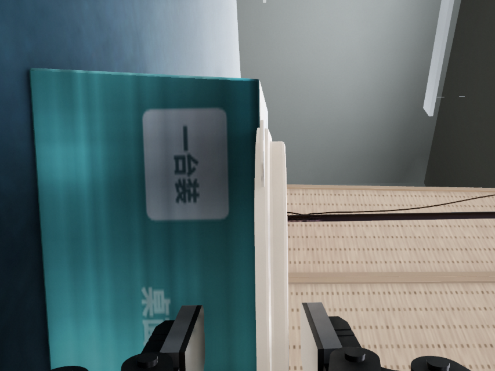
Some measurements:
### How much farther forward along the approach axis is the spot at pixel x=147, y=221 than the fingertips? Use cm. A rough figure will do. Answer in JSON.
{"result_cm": 2}

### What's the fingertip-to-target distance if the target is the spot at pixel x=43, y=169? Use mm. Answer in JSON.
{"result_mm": 96}

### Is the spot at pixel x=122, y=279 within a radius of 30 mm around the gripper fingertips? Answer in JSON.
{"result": false}

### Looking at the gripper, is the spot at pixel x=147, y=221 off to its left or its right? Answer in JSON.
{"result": "left"}

